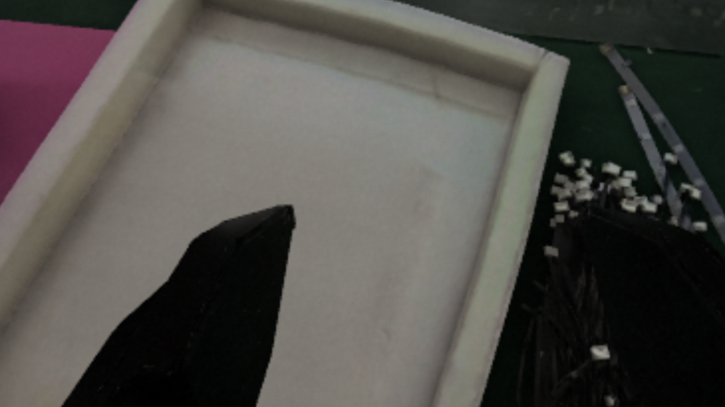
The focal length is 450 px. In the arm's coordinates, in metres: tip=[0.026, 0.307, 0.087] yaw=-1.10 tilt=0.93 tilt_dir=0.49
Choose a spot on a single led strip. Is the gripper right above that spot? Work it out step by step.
Single led strip: at (682, 153)
Going straight down, the gripper lands at: (423, 309)
Offset right in the image ≈ 0.187 m
Offset up in the image ≈ 0.108 m
Image right, in the arm's axes = (cos(yaw), sin(yaw)) = (cos(-1.10), sin(-1.10)) = (0.454, -0.891)
Image up, in the arm's axes = (-sin(yaw), cos(yaw)) = (0.891, 0.454)
Move = offset right · image right + offset up · image up = 0.187 · (0.454, -0.891) + 0.108 · (0.891, 0.454) = (0.181, -0.118) m
Target = tip + move = (0.026, 0.307) + (0.181, -0.118) = (0.207, 0.189) m
Length of the move = √(0.181² + (-0.118)²) = 0.216 m
Lined up (within 0.02 m)? 0.216 ≥ 0.02, so no
